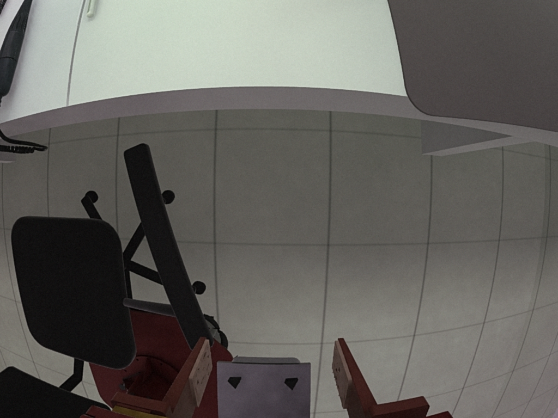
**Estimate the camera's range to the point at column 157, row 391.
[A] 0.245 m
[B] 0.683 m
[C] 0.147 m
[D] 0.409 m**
[B]

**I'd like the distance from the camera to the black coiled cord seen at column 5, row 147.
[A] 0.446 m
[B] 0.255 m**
[B]

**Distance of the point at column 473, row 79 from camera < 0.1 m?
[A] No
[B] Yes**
[A]

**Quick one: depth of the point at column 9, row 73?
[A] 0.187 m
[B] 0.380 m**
[A]

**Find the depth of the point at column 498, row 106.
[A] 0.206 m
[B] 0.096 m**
[A]

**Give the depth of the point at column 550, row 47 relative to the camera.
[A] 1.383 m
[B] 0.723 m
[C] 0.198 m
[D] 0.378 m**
[C]

